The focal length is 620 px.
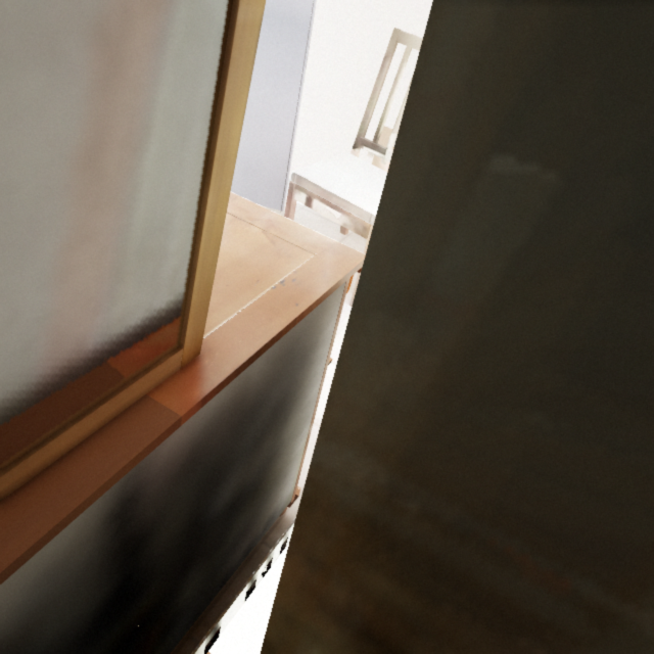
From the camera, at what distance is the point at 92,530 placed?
799 millimetres

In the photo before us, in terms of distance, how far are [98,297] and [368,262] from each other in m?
0.298

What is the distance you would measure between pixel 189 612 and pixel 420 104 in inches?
47.10

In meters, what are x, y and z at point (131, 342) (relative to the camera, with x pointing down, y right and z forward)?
(0.020, -0.246, 0.778)

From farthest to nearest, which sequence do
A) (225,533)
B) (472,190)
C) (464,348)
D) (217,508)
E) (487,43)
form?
1. (225,533)
2. (217,508)
3. (464,348)
4. (472,190)
5. (487,43)

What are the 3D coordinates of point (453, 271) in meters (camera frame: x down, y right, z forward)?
(-0.058, 0.132, 0.647)

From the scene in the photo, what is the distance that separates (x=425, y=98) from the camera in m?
0.576

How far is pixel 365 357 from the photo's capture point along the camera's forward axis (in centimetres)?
76.6

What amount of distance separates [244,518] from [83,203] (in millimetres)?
988

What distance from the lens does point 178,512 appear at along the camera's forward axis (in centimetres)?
102.9

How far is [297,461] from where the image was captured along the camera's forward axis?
5.197ft

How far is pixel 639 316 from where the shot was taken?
1.878 ft

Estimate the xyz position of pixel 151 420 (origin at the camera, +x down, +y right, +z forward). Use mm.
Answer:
(127, -238, 838)

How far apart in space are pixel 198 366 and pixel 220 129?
38.5 cm

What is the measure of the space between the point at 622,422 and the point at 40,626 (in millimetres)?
747

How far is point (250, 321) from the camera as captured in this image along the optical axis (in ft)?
3.413

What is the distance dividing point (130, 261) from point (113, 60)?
229 millimetres

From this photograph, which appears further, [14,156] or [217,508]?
[217,508]

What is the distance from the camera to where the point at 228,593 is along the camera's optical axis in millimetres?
1568

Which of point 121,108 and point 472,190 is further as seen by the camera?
point 472,190

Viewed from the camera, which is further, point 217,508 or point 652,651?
point 217,508

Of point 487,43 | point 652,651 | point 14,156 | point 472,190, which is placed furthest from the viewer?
point 652,651

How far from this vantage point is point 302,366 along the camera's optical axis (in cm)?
126.2
